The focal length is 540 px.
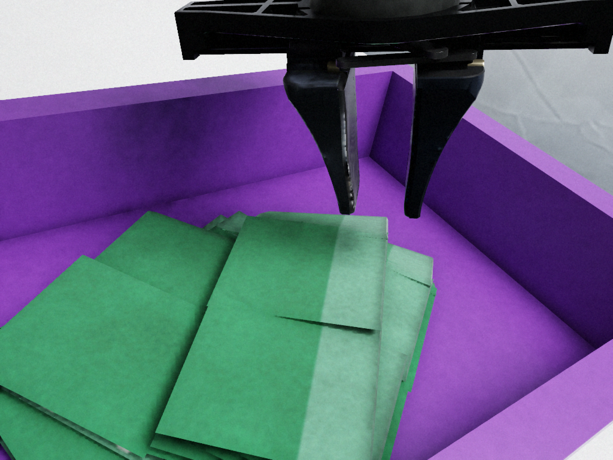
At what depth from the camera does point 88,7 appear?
61.0 cm

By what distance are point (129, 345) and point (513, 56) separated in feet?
2.27

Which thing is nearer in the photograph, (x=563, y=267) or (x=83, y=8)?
(x=563, y=267)

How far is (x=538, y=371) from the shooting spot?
0.30m

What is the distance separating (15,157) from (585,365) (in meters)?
0.28

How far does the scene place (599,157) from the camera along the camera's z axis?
0.71 metres

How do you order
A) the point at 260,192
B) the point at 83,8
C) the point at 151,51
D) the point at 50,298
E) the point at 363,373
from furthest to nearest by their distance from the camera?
the point at 83,8 > the point at 151,51 > the point at 260,192 > the point at 50,298 > the point at 363,373

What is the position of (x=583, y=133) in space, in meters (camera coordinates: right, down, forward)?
(0.367, -0.127, 0.713)

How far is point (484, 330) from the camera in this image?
315 millimetres

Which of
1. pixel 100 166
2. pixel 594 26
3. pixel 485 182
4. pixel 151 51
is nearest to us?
pixel 594 26

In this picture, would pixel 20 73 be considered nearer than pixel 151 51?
Yes

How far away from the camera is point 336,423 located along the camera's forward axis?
0.695 ft

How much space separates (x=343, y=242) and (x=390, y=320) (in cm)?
5.0

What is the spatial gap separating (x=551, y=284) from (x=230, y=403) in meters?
0.22

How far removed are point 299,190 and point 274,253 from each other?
118 mm

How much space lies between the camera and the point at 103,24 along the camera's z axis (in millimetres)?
580

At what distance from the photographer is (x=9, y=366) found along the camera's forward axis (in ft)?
0.74

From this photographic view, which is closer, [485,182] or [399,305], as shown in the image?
[399,305]

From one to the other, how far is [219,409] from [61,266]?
0.15m

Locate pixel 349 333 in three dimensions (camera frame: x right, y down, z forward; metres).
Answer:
(0.020, 0.048, 0.247)

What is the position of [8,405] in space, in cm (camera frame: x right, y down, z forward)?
(-12.3, 7.2, 22.2)

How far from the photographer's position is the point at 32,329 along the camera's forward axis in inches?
9.47

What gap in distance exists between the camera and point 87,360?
234 millimetres
